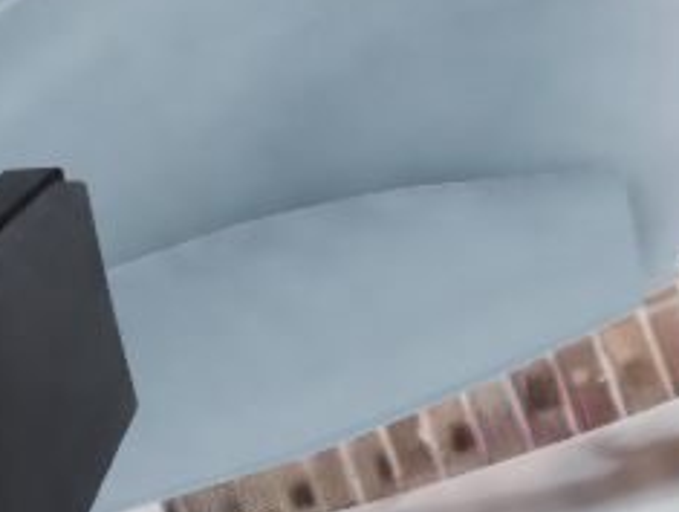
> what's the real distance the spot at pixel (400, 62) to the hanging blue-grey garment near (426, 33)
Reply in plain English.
Just about 0.5 inches.
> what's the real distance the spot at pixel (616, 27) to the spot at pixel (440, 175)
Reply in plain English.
Just about 2.8 inches.
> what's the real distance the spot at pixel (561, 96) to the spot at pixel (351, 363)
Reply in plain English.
Just about 3.5 inches.
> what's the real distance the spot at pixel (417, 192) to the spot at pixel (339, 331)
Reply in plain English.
Just about 1.5 inches.
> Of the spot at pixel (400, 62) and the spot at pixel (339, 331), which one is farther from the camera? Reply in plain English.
My answer is the spot at pixel (400, 62).
